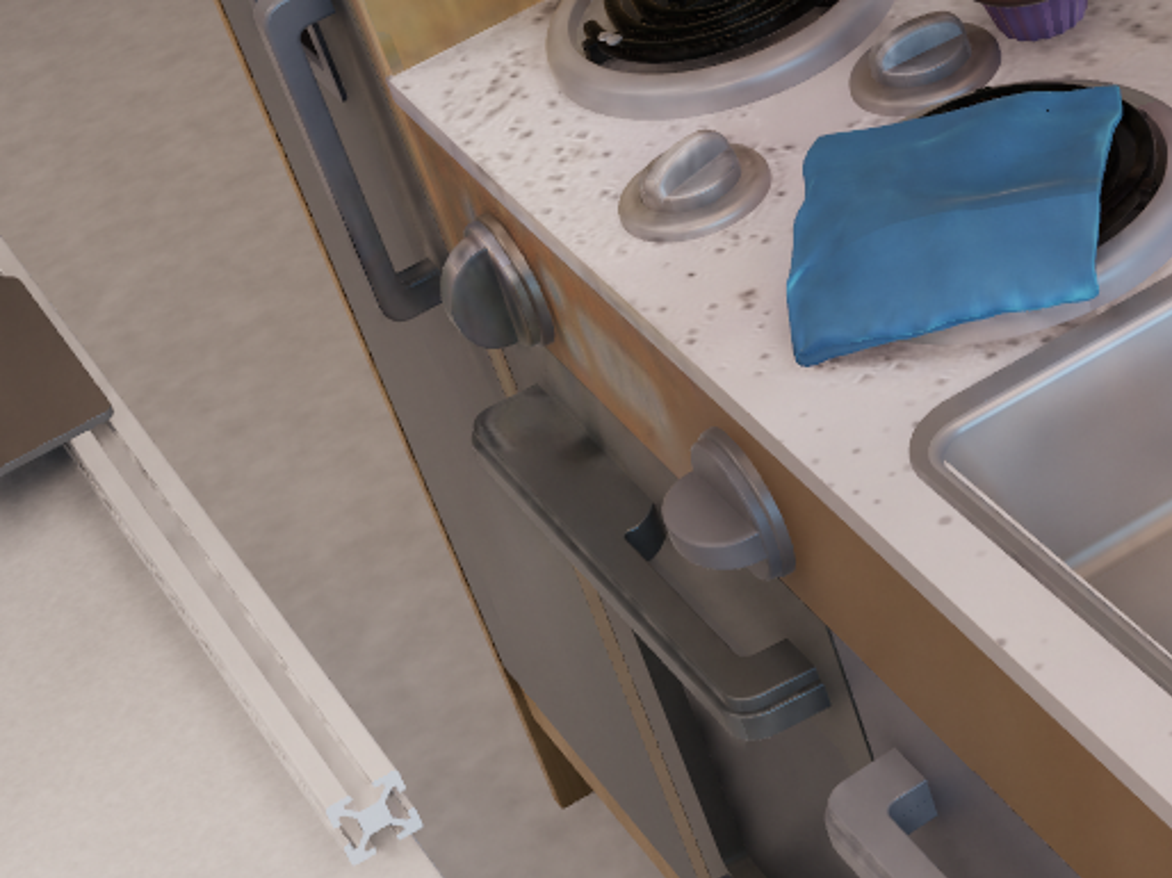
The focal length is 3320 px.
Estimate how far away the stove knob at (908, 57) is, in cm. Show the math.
Physical size ≈ 3.6 cm
Edge pixels: (873, 75), (964, 30)
Size in the image = √((964 - 873)² + (75 - 30)²) = 102 px
Distance from the camera = focal length × physical size / size in the image = 3320 × 3.6 / 102 = 117.2 cm
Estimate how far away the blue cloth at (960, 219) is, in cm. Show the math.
Physical size ≈ 10.4 cm
Edge pixels: (791, 256), (1101, 190)
Size in the image = √((1101 - 791)² + (256 - 190)²) = 317 px
Distance from the camera = focal length × physical size / size in the image = 3320 × 10.4 / 317 = 108.9 cm
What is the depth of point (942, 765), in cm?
105.7
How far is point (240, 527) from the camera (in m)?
2.169
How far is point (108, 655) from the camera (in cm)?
91.3
